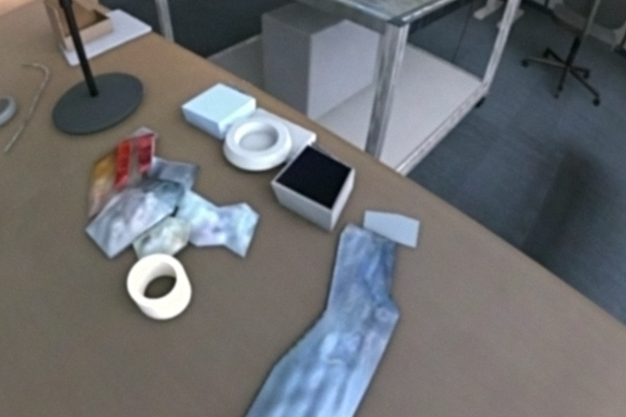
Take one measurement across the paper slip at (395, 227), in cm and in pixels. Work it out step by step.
Physical span: about 8.0 cm
Edges: (364, 217), (417, 235)
Span in pixels = sqrt((417 - 364)^2 + (235 - 217)^2) = 56 px
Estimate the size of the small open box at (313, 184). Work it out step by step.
Physical span: about 10.2 cm
Edges: (297, 213), (331, 154)
Span in pixels = sqrt((331 - 297)^2 + (213 - 154)^2) = 68 px
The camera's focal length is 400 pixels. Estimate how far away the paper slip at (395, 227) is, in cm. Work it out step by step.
Distance = focal length * physical span / span in pixels = 400 * 8.0 / 56 = 57.1 cm
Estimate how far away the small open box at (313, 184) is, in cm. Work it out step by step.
Distance = focal length * physical span / span in pixels = 400 * 10.2 / 68 = 60.0 cm
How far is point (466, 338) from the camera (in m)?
0.423
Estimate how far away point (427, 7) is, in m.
0.921
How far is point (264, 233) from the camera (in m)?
0.540
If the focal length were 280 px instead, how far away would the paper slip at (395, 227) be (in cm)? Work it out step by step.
Distance = focal length * physical span / span in pixels = 280 * 8.0 / 56 = 40.0 cm
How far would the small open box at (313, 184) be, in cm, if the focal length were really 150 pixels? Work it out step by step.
Distance = focal length * physical span / span in pixels = 150 * 10.2 / 68 = 22.5 cm
